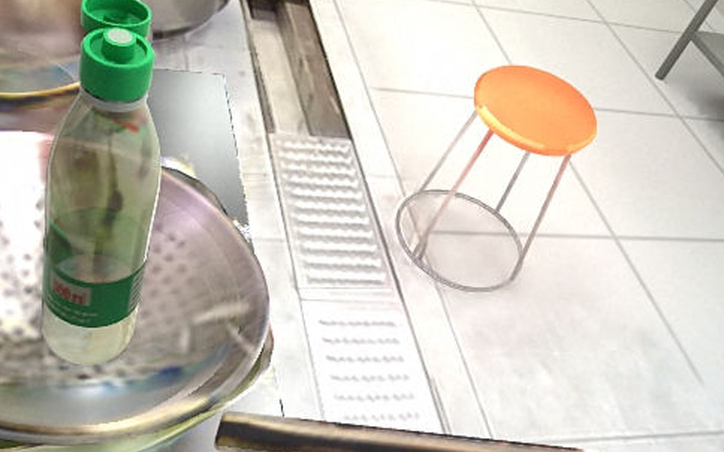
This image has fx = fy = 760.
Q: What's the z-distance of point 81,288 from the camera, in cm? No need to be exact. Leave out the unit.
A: 43
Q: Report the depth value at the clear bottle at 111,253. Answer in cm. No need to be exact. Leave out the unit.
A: 42
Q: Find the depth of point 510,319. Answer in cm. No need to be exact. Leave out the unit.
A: 183
